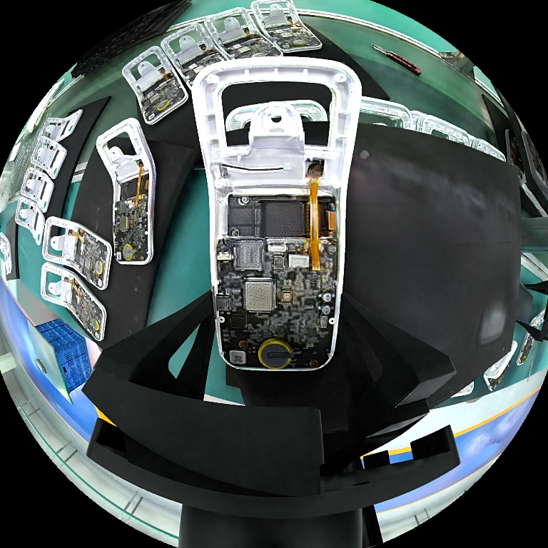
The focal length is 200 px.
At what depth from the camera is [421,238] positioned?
4.56 inches

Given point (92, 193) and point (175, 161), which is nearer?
point (175, 161)

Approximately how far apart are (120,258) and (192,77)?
0.922 feet

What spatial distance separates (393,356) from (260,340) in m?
0.08

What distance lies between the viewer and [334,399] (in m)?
0.13

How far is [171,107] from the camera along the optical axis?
0.599 feet

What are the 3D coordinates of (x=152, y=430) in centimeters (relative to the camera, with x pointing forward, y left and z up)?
(3.2, 3.0, -3.9)

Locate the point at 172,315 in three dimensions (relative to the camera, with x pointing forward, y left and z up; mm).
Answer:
(78, 44, -18)

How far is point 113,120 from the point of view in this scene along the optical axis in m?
0.21

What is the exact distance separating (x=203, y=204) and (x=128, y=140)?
170 millimetres

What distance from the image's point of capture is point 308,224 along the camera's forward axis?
10.6 centimetres

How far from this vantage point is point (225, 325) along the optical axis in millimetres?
113

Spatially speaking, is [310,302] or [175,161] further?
[175,161]

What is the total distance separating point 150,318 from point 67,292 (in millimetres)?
209

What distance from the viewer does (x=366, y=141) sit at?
106 millimetres

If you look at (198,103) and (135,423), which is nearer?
(135,423)

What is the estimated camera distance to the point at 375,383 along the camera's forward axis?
0.207 feet

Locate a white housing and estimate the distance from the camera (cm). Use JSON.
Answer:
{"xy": [294, 48], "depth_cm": 16.0}
